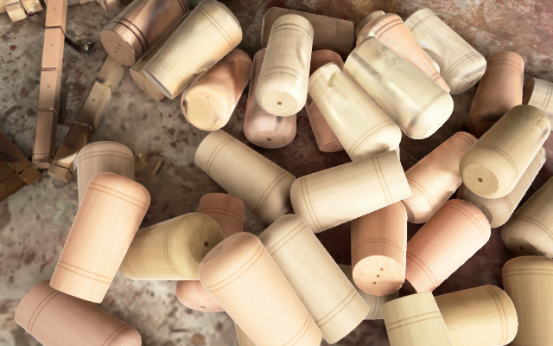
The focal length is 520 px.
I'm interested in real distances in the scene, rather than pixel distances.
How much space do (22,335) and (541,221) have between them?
61.9 cm

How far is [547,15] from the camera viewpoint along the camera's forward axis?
2.777 feet

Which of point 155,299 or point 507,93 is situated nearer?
point 155,299

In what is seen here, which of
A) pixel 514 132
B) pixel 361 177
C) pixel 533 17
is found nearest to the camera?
pixel 361 177

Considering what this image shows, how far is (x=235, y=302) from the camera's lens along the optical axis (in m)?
0.471

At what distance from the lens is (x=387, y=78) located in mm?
600

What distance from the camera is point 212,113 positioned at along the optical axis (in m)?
0.636

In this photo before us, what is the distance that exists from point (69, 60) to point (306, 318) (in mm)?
504

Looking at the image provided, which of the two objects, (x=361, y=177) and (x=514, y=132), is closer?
(x=361, y=177)

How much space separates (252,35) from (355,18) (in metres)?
0.164

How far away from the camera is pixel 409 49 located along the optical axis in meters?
0.650

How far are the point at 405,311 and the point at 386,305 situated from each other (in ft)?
0.074

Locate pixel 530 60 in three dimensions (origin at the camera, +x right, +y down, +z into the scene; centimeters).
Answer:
(39.1, -17.2, 80.5)

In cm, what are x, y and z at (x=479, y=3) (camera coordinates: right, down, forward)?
(32.7, -27.3, 84.6)

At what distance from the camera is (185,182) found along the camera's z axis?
26.82 inches

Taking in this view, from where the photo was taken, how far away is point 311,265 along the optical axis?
0.515m

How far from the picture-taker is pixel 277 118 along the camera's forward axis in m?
0.652

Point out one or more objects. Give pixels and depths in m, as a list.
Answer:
- grooved stick (40, 139): 0.666 m
- wooden leg (265, 195): 0.614 m
